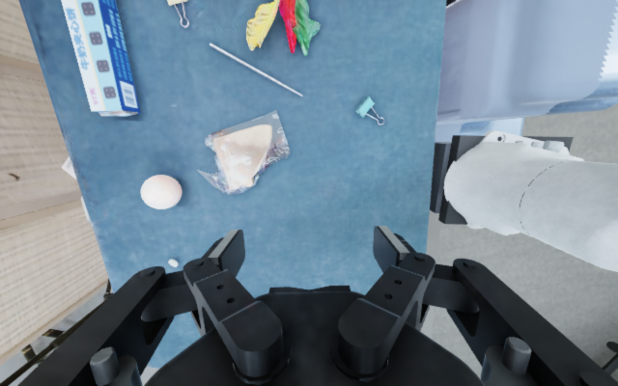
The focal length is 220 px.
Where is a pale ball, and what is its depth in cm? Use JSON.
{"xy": [166, 194], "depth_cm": 39.0}
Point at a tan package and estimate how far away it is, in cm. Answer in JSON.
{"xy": [252, 137], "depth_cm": 39.9}
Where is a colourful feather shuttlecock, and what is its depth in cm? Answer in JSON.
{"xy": [294, 31], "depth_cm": 37.0}
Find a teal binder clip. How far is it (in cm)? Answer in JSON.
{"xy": [366, 107], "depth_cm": 39.8}
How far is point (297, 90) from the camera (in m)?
0.399
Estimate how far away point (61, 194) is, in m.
0.937
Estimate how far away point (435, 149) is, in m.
0.456
